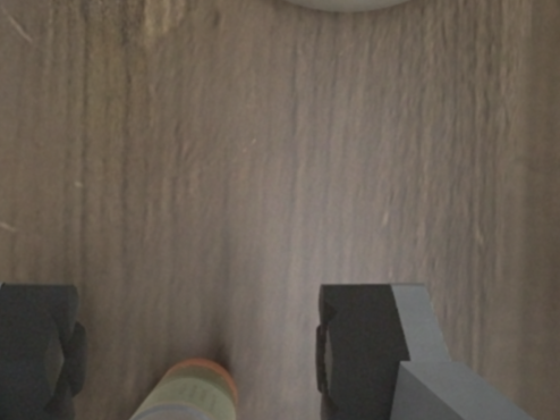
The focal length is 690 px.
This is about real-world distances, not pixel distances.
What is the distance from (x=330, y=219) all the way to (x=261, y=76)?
54mm

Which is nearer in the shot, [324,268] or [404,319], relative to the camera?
[404,319]

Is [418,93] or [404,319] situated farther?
[418,93]

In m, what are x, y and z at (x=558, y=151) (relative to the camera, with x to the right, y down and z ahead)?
(0.095, -0.020, 0.239)

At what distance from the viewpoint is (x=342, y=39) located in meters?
0.239

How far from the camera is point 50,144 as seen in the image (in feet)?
0.761

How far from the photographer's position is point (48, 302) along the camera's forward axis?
91mm

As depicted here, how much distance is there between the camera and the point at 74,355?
0.319 ft

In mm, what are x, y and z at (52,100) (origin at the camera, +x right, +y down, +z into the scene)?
(-78, -37, 233)

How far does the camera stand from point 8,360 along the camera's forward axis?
82mm

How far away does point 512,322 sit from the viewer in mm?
234

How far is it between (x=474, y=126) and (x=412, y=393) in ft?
0.563

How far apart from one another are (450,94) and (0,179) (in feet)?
0.513

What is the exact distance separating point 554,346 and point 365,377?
0.171 metres

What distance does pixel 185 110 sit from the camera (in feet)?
0.771

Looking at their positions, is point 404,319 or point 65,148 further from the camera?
point 65,148

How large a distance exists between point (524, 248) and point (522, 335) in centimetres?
2.9

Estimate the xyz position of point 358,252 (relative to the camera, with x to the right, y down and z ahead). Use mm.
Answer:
(27, 14, 233)

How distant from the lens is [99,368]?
0.226 metres

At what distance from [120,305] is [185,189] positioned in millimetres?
45

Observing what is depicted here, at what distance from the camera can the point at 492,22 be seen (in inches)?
9.53
